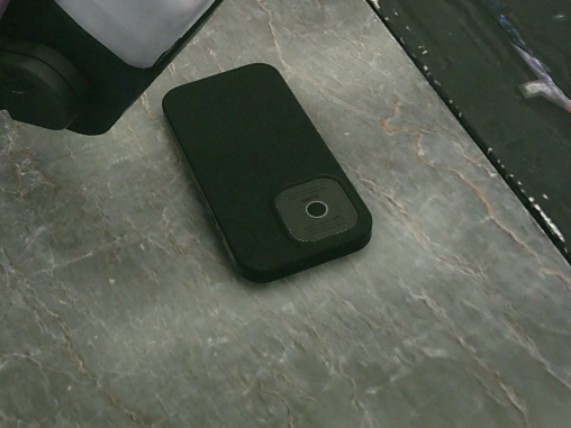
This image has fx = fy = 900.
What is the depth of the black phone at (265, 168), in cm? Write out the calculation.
True span ≈ 7.8 cm
Endpoints: (202, 199), (324, 141)
Span in pixels = √((324 − 202)² + (199 − 141)²) = 135 px
Depth = focal length × true span ÷ span in pixels = 900 × 7.8 ÷ 135 = 52.0 cm
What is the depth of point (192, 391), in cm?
42.0
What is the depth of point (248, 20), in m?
0.608
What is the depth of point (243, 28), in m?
0.602
